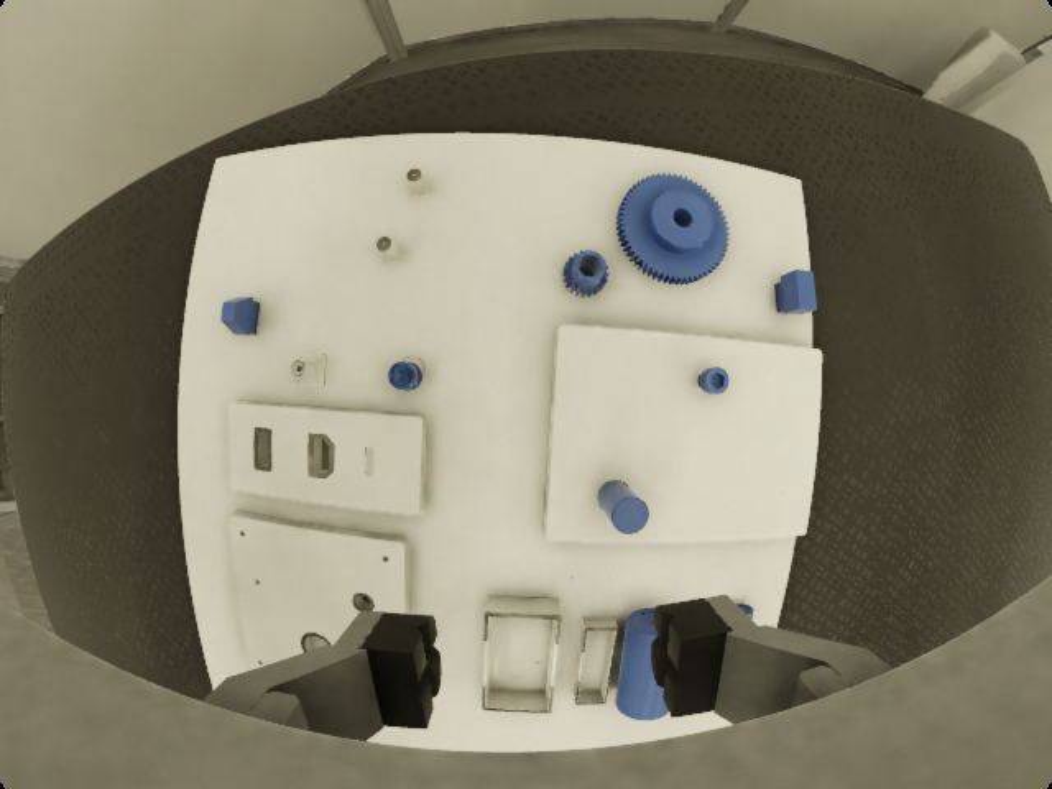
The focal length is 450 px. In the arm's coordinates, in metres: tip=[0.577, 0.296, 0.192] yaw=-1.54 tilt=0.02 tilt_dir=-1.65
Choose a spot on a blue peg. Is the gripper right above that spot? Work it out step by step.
Blue peg: pixel (612, 493)
Spot straight below the gripper: (531, 491)
Offset right in the image ≈ 0.035 m
Offset up in the image ≈ 0.005 m
Image right, in the arm's axes = (cos(yaw), sin(yaw)) = (cos(-1.54), sin(-1.54)) = (0.031, -1.000)
Image up, in the arm's axes = (-sin(yaw), cos(yaw)) = (1.000, 0.031)
Move = offset right × image right + offset up × image up = 0.035 × (0.031, -1.000) + 0.005 × (1.000, 0.031) = (0.006, -0.035) m
Goal = tip + move = (0.577, 0.296) + (0.006, -0.035) = (0.583, 0.261) m
Length of the move = √(0.006² + (-0.035)²) = 0.036 m
Lined up (within 0.02 m)? 0.036 ≥ 0.02, so no
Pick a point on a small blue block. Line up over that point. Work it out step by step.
Small blue block: pixel (239, 314)
Spot straight below the gripper: (531, 491)
Offset right in the image ≈ -0.151 m
Offset up in the image ≈ 0.098 m
Image right, in the arm's axes = (cos(yaw), sin(yaw)) = (cos(-1.54), sin(-1.54)) = (0.031, -1.000)
Image up, in the arm's axes = (-sin(yaw), cos(yaw)) = (1.000, 0.031)
Move = offset right × image right + offset up × image up = -0.151 × (0.031, -1.000) + 0.098 × (1.000, 0.031) = (0.093, 0.154) m
Goal = tip + move = (0.577, 0.296) + (0.093, 0.154) = (0.670, 0.450) m
Length of the move = √(0.093² + 0.154²) = 0.180 m
Lined up before the move (within 0.02 m)? 0.180 ≥ 0.02, so no
